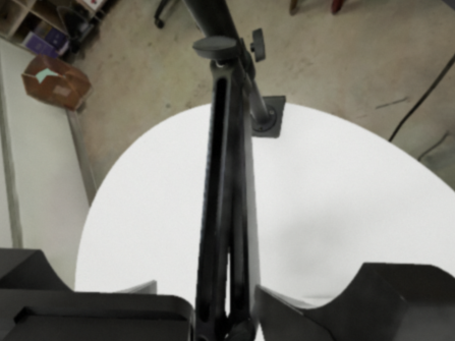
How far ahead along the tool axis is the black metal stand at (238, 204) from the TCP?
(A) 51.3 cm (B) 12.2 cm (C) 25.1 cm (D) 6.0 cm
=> (D)
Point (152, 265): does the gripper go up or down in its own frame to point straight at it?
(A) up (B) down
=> (B)
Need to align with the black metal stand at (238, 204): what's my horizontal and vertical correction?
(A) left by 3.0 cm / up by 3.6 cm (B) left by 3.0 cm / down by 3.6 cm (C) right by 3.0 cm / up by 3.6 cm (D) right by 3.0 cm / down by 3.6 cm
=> (C)
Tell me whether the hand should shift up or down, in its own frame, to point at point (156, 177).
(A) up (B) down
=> (B)
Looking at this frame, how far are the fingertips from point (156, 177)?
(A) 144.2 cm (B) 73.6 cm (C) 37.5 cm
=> (C)
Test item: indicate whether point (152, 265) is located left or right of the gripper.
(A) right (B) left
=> (B)
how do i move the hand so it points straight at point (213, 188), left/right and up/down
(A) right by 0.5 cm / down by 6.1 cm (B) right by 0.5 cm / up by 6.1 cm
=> (B)
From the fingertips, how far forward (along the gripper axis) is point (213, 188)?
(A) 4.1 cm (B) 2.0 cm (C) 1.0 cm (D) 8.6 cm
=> (A)
